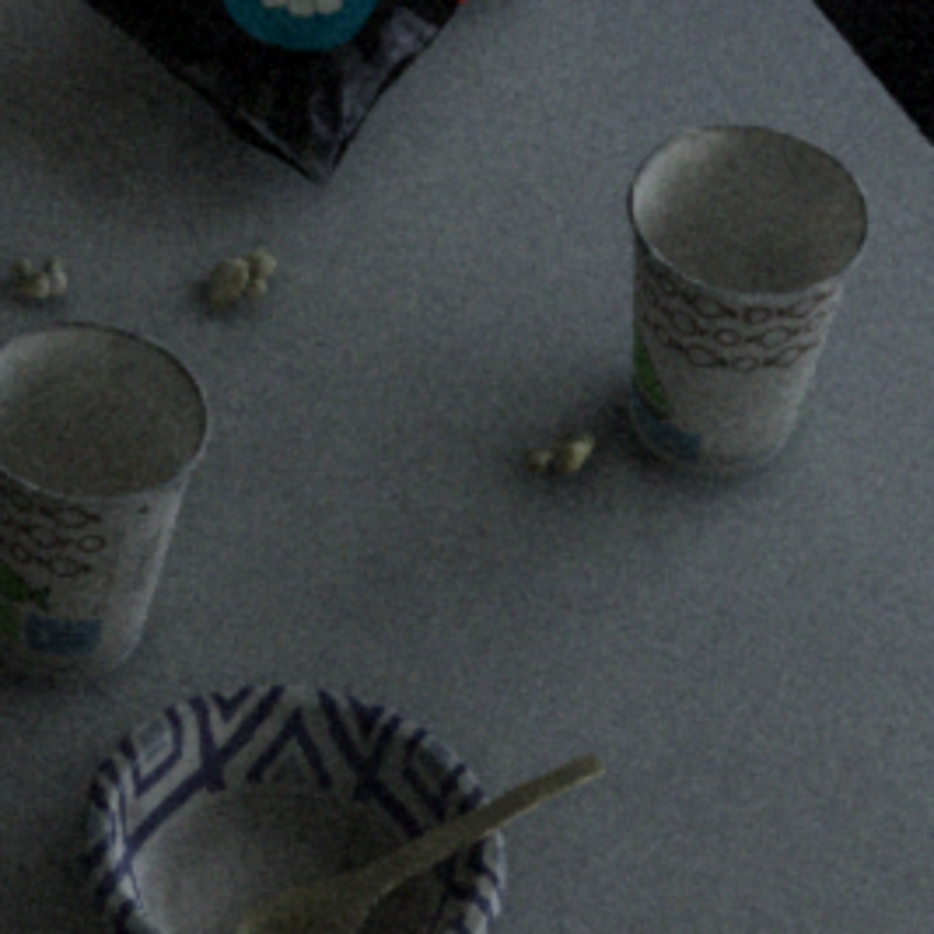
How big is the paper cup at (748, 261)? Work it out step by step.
Real size ≈ 13.2 cm
Edges: (748, 122), (748, 471)
Size in the image = 471 − 122 = 349 px
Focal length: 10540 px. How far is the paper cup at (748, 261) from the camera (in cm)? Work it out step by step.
Distance = focal length × real size ÷ size in the image = 10540 × 13.2 ÷ 349 = 398.6 cm
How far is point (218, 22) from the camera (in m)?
4.00
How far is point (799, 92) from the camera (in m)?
4.05
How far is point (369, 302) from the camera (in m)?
3.96
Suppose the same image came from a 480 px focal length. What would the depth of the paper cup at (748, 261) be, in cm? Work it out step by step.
Distance = focal length × real size ÷ size in the image = 480 × 13.2 ÷ 349 = 18.2 cm
